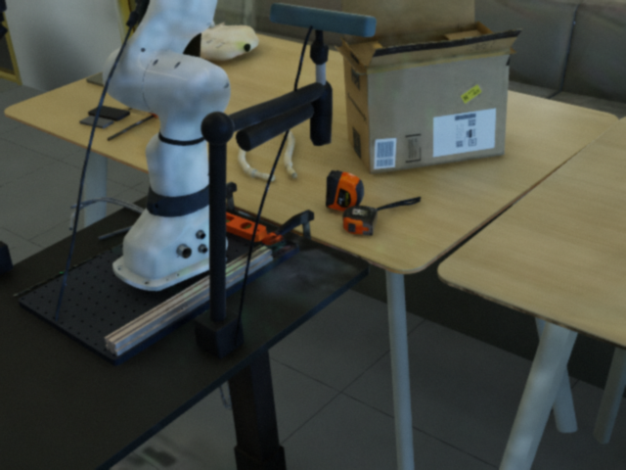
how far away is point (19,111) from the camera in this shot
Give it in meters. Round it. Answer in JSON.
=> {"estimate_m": 2.6}
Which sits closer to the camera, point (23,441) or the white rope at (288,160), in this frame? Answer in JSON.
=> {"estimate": "point (23,441)"}
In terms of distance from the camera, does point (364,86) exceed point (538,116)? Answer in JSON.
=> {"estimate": false}
